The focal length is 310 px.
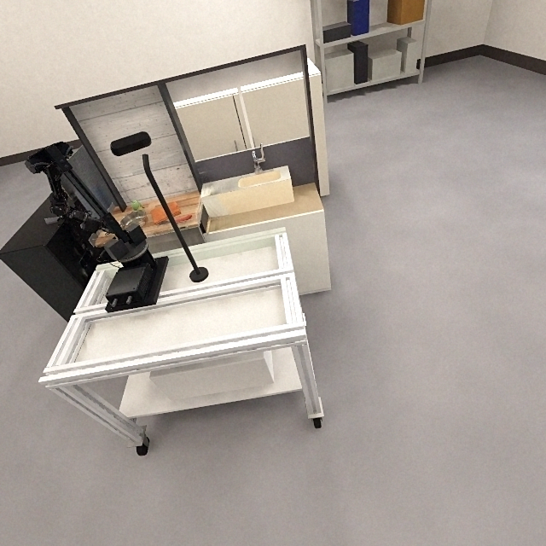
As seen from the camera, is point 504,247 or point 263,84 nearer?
point 504,247

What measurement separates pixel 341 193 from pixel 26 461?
1.977 metres

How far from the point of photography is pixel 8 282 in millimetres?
1978

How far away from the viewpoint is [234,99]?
5.056 feet

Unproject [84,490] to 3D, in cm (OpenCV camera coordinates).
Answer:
(-61.5, 70.9, 101.2)

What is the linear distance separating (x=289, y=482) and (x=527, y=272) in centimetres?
123.8

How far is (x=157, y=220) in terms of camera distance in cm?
112.7

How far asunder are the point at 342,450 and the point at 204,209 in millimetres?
957

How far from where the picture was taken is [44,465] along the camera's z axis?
3.597 feet

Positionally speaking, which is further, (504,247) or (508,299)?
(504,247)

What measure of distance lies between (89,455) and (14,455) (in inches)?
12.12

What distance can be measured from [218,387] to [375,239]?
1.094 metres

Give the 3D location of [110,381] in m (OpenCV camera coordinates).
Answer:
(-0.677, 0.453, 1.295)

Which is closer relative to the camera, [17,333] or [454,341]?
[454,341]

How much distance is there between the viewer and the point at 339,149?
2.435m

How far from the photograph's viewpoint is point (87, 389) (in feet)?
2.726

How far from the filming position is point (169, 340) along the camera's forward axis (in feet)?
2.612

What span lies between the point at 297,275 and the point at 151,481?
887mm

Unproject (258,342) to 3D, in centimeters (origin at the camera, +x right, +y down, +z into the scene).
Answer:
(-3.1, 15.5, 69.4)

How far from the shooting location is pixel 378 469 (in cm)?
90.2

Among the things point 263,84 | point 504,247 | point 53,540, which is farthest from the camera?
point 263,84

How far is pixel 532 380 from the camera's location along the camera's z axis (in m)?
0.993

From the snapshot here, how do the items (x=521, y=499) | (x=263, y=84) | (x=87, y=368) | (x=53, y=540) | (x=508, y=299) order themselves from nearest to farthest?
(x=87, y=368), (x=521, y=499), (x=53, y=540), (x=508, y=299), (x=263, y=84)
